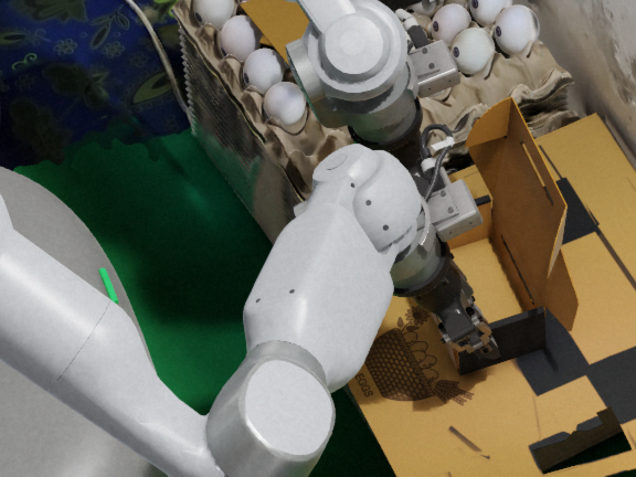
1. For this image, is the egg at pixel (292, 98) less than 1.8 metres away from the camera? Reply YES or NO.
NO.
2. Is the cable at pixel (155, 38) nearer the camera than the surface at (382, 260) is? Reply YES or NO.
NO.
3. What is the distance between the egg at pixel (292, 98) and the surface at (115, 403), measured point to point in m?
0.78
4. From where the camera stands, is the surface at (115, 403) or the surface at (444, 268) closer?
surface at (115, 403)
